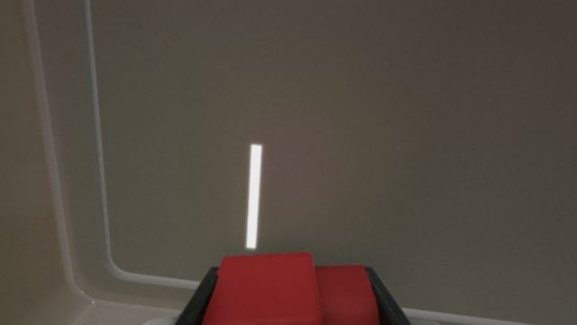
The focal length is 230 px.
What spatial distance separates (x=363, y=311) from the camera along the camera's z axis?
75mm

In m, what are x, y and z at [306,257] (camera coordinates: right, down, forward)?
(0.007, 0.039, 0.096)

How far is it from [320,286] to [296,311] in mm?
14

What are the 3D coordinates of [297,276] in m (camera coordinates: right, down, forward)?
(0.003, 0.042, 0.086)

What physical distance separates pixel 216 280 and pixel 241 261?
0.040ft

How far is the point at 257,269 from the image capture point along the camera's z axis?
9.1cm

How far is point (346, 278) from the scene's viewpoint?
86 millimetres

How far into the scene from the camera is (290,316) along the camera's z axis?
0.233ft

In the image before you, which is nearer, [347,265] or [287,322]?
[287,322]

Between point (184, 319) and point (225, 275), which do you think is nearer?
point (184, 319)

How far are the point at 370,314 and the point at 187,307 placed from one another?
58mm

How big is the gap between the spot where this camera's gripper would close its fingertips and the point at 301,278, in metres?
0.02

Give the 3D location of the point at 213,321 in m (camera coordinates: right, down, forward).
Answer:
(-0.023, 0.049, 0.071)

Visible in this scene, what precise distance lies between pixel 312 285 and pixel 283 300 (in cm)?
1.1

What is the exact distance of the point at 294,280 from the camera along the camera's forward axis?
0.09 meters

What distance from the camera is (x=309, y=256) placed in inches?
3.79

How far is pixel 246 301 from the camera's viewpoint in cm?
7.7

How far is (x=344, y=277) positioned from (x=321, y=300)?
0.53 inches

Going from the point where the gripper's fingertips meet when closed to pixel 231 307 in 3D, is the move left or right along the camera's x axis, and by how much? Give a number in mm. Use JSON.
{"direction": "left", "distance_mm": 20}

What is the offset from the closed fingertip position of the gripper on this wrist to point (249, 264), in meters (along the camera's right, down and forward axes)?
(-0.017, -0.012, -0.009)

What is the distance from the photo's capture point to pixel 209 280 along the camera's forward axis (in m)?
0.09

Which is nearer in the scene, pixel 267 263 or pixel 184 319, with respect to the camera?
pixel 184 319

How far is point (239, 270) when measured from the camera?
0.299 feet
